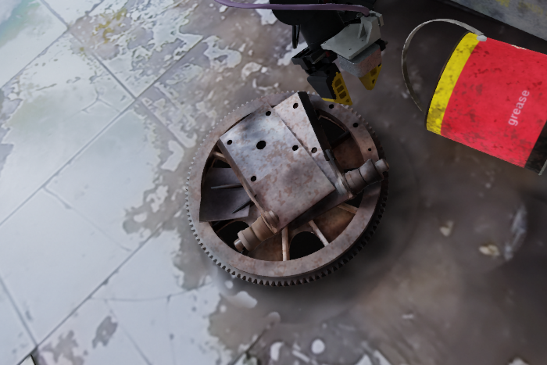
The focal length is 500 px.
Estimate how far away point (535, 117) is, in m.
0.61
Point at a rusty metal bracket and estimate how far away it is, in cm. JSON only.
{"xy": [292, 172], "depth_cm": 73.5}
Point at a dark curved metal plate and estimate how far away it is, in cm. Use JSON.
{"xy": [219, 202], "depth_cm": 79.2}
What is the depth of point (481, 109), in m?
0.64
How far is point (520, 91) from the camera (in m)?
0.62
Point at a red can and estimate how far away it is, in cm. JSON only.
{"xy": [493, 109], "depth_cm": 63.6}
